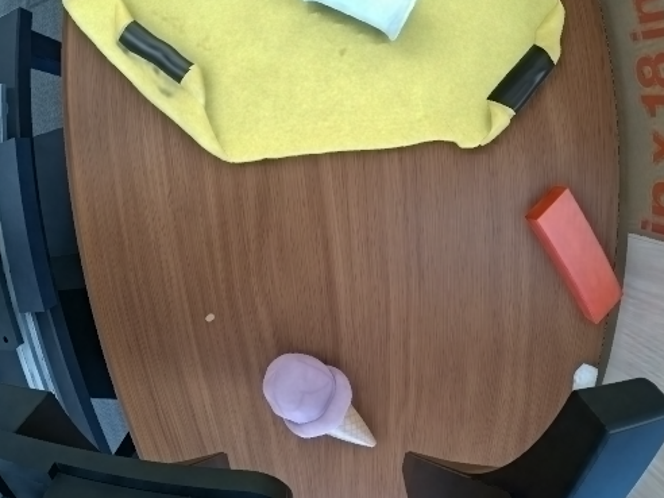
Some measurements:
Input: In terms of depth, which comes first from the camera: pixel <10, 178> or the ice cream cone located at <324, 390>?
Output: The ice cream cone located at <324, 390>
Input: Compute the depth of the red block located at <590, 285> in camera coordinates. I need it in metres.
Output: 0.197 metres
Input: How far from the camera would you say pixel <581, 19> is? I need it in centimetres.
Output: 17.7 centimetres
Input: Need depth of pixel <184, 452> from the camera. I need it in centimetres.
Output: 22.4 centimetres
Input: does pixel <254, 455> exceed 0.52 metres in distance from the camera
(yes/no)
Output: No
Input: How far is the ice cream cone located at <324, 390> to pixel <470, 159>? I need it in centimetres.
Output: 14.0 centimetres
